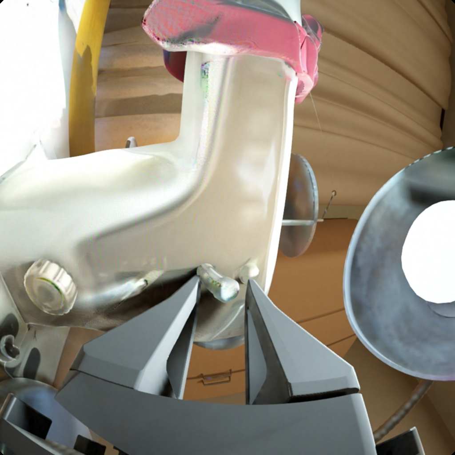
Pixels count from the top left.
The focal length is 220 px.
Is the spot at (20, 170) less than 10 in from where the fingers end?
yes

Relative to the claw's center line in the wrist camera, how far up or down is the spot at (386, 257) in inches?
0.5 up

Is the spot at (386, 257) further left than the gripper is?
no

